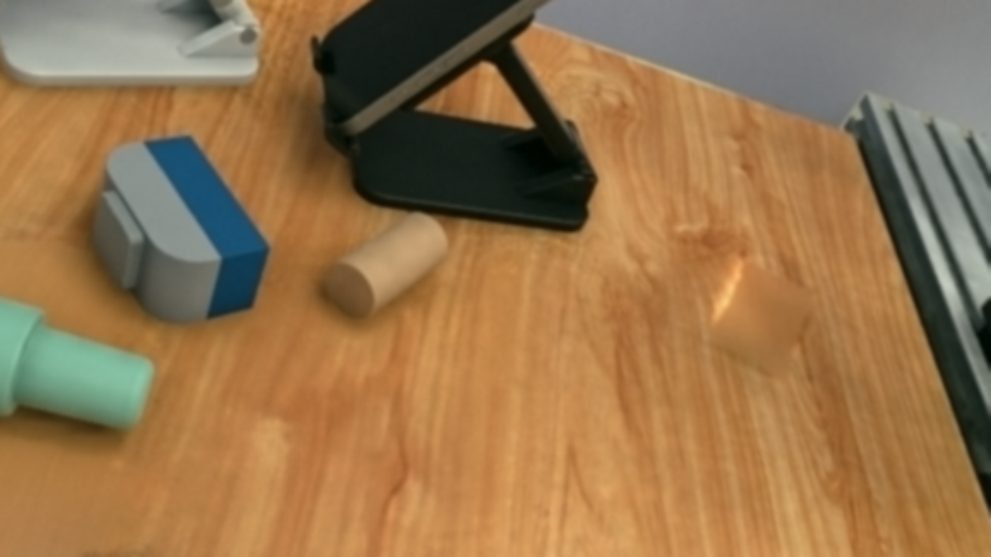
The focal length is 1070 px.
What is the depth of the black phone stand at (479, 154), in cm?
48.5
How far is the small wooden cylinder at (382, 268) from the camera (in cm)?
43.8
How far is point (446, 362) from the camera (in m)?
0.409
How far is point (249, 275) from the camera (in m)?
0.380
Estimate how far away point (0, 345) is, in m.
0.310
